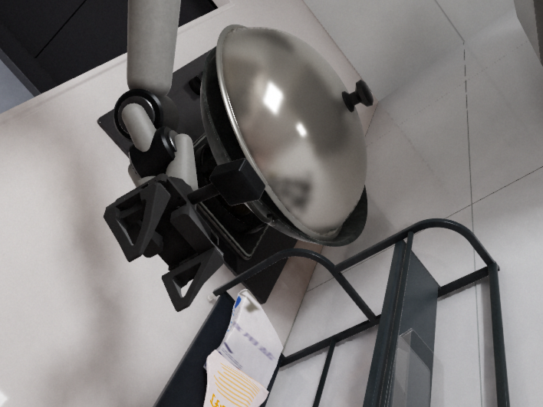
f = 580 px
Query: Looking at this photo, what's the depth of the surface at (382, 259) (inches)?
Result: ~42.7 inches
Query: Looking at this photo, what's the depth of the steel wok cover at pixel (312, 103) (inches)?
Result: ~35.3 inches
Query: Looking at this photo, what's the depth of the surface at (347, 286) (inches)?
Result: ~34.3 inches
Query: Looking at this photo, what's the depth of the surface at (516, 257) (inches)?
Result: ~31.2 inches
Query: Looking at this photo, what's the depth of the black metal shelf at pixel (404, 303) (inches)?
Result: ~27.8 inches
Query: Looking at this photo, what's the depth of the surface at (321, 173) (inches)?
Result: ~35.3 inches
Query: In terms of distance to the camera, which is greater: the surface at (389, 216) or the surface at (274, 363)?
Result: the surface at (389, 216)
